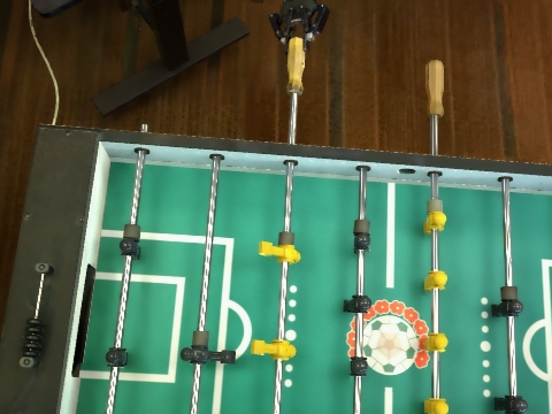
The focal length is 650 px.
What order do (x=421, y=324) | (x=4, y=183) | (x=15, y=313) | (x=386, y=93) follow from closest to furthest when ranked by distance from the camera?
(x=15, y=313)
(x=421, y=324)
(x=4, y=183)
(x=386, y=93)

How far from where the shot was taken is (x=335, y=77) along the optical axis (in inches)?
90.22

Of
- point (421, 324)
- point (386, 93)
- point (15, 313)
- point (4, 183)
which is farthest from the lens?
point (386, 93)

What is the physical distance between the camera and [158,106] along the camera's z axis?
7.316 feet

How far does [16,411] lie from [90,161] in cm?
46.4

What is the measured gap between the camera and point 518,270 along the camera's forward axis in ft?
4.49

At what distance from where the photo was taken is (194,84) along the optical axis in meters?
2.26

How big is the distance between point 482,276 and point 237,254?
51.7 centimetres

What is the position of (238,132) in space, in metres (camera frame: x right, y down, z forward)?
(-0.126, -0.251, 2.219)

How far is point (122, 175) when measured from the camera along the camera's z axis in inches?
54.42

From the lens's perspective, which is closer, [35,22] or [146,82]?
[146,82]

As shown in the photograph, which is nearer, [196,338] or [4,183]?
[196,338]

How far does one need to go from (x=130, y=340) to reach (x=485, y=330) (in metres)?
0.72

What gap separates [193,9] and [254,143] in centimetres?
120.9

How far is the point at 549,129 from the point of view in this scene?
2.28 m

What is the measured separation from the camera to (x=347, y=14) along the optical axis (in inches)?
92.96

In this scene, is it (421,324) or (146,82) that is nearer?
(421,324)

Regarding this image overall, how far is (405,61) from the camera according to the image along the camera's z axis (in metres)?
2.32

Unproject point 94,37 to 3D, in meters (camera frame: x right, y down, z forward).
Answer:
(-0.624, -0.585, 2.286)

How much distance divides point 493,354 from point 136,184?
798mm

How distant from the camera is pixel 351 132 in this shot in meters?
2.24

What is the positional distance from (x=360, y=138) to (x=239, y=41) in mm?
547

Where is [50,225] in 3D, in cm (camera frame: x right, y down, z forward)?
(-41.8, 3.5, 123.2)
